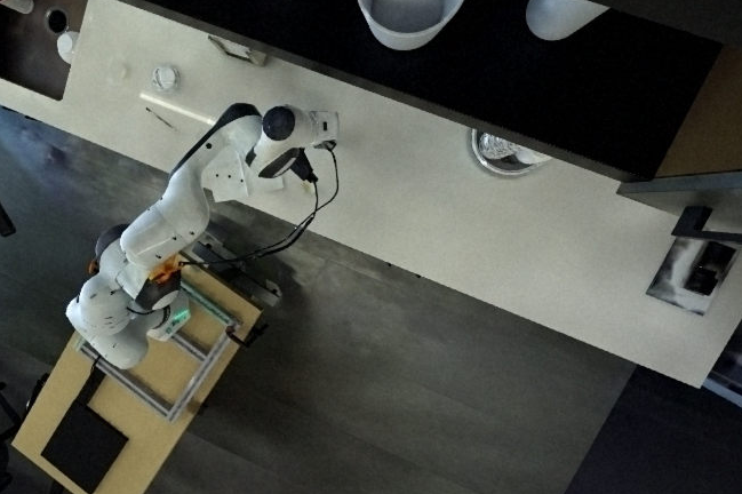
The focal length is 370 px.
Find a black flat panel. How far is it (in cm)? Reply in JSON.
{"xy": [68, 449], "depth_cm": 152.1}
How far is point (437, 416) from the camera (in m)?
2.07
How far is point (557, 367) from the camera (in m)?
1.95
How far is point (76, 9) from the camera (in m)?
1.41
